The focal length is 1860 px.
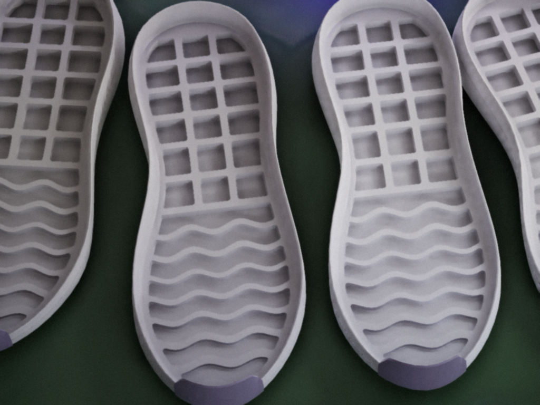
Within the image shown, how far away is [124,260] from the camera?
883mm

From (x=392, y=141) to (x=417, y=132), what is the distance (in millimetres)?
13

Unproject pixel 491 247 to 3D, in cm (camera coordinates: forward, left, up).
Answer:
(86.9, -10.3, -2.1)

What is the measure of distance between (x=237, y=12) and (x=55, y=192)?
0.13 metres

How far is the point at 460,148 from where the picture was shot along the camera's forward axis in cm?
89.6

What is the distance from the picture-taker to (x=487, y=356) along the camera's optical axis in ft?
2.78

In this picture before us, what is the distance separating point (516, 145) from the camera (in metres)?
0.89

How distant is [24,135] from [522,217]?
24.4 centimetres

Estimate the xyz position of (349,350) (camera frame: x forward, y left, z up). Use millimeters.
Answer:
(852, -36, -68)

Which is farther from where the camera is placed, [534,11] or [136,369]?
[534,11]

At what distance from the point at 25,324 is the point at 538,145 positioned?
260 mm

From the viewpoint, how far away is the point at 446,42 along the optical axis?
0.93 metres

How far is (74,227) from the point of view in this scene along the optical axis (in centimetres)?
88.3

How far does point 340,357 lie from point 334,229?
6.3cm

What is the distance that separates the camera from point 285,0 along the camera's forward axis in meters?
0.97

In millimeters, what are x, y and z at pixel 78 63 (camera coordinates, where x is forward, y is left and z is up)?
(939, 96, 70)

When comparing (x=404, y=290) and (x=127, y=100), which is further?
(x=127, y=100)

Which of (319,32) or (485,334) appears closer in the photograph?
(485,334)

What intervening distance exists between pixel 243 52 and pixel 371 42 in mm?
65

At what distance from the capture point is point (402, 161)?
89.6 cm

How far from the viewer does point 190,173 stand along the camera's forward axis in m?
0.89
